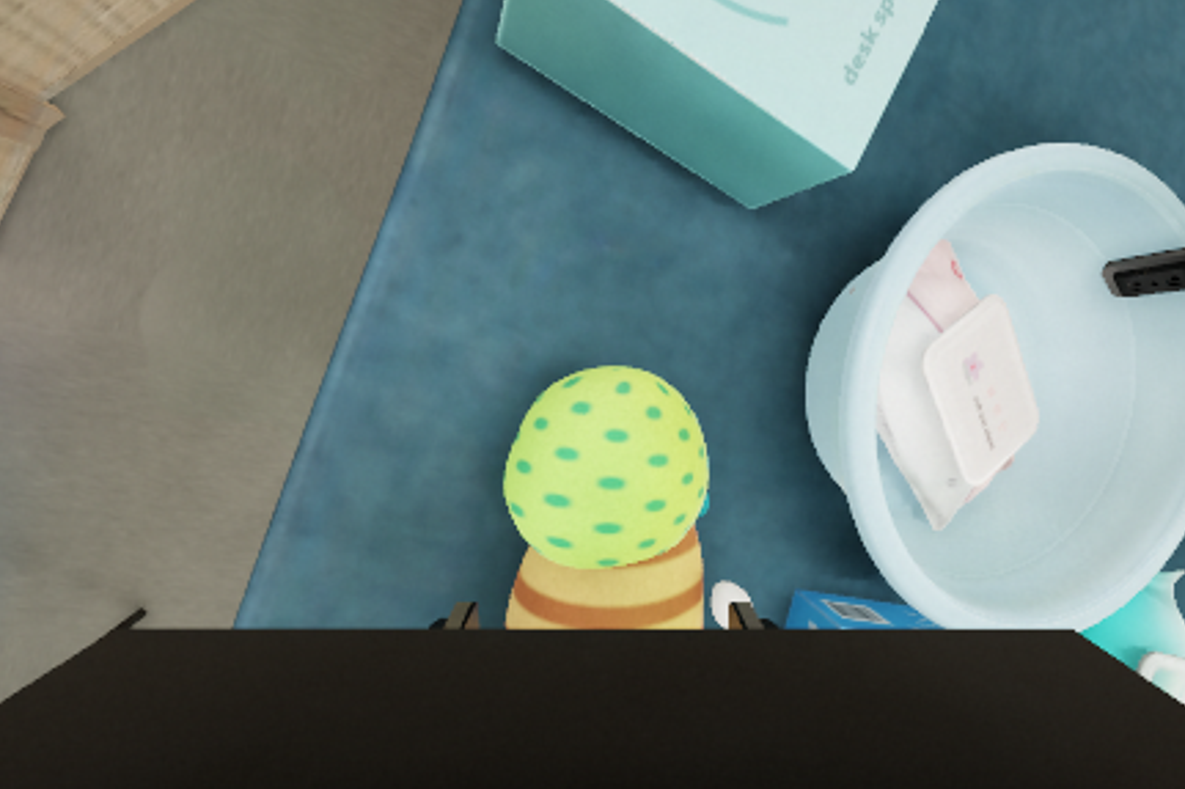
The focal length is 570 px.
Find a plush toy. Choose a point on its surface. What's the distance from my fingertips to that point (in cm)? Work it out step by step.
Where the fingertips would meet: pixel (604, 620), depth ≈ 20.0 cm
Plush toy: pixel (567, 468), depth ≈ 23.7 cm
Forward = object depth - fingertip depth = 23.7 - 20.0 = 3.7 cm
Right of the fingertips ≈ -1.5 cm
Down from the fingertips ≈ -4.5 cm
Straight-line distance = sqrt(forward^2 + right^2 + down^2) = sqrt(3.7^2 + (-1.5)^2 + (-4.5)^2) = 6.0 cm
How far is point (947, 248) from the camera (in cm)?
34.8
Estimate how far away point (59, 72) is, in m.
0.78
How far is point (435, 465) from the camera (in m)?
0.30
